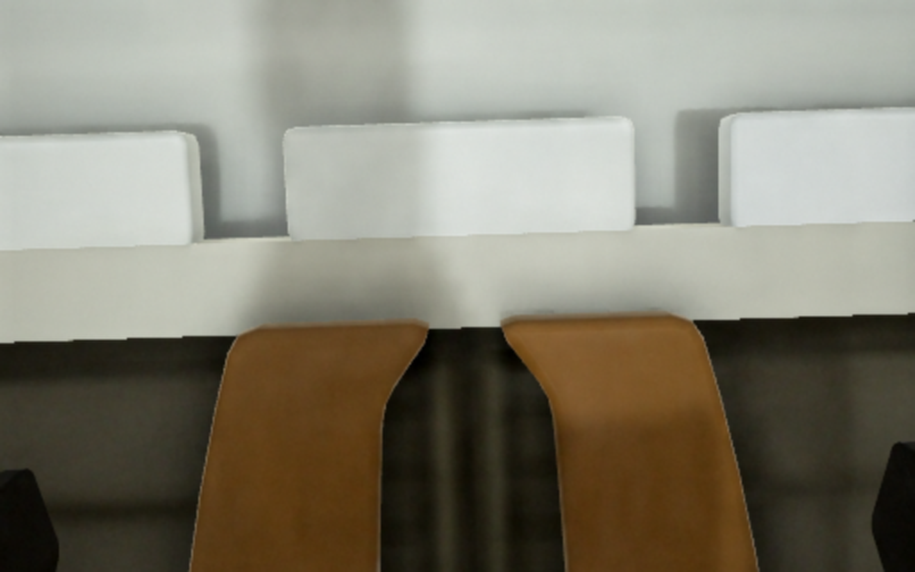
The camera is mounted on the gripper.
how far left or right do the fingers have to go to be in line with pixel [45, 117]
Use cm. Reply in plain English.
7.7cm to the left or so.
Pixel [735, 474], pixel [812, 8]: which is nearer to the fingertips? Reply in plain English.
Pixel [735, 474] — that one's closer.
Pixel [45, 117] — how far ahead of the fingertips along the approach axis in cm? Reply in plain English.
8.5cm more.
